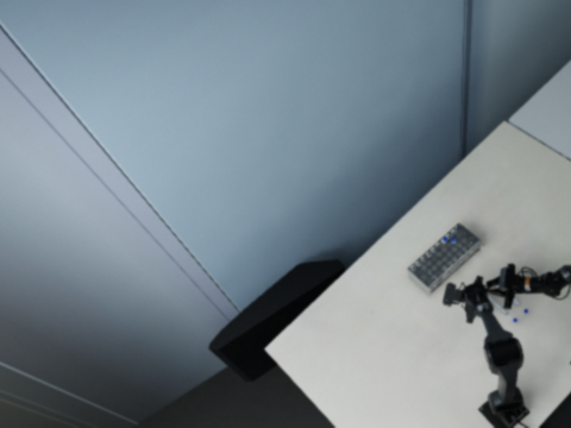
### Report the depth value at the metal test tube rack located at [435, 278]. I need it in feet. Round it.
7 feet

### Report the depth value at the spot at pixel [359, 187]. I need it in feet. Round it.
9 feet

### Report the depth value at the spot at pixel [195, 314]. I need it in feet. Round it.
8 feet

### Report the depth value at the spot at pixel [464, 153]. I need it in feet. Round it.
11 feet

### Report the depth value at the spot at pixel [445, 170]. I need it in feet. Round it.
11 feet

